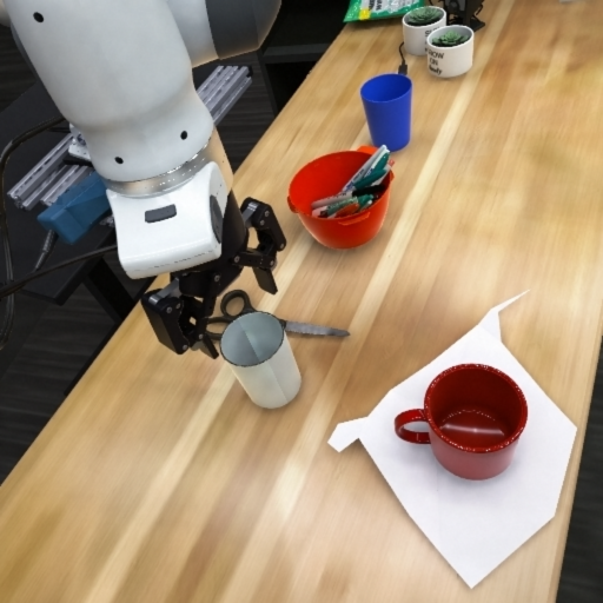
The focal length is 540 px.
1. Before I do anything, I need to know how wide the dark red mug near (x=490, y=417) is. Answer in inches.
Approx. 3.6 in.
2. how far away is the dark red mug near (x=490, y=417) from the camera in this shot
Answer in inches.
Approx. 21.5 in.
